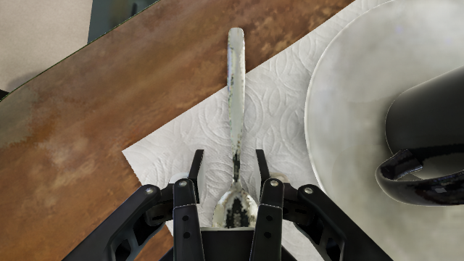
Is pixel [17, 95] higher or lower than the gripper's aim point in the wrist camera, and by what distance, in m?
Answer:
Go 0.037 m up.
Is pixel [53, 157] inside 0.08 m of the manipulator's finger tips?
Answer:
nope
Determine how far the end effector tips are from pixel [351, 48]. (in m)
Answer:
Roughly 0.136 m.
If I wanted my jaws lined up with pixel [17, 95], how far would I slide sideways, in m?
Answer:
Probably 0.196 m left.
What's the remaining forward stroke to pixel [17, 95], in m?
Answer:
Approx. 0.048 m.
